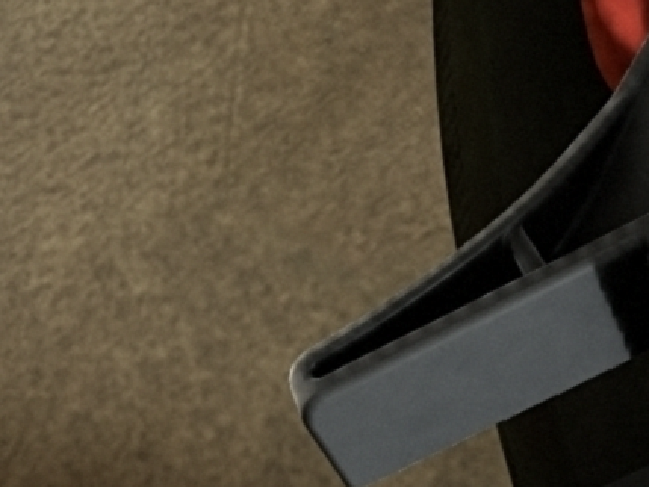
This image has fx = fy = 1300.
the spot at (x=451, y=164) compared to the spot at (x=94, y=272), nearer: the spot at (x=451, y=164)
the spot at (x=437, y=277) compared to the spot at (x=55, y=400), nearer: the spot at (x=437, y=277)
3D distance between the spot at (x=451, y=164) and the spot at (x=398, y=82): 21 in
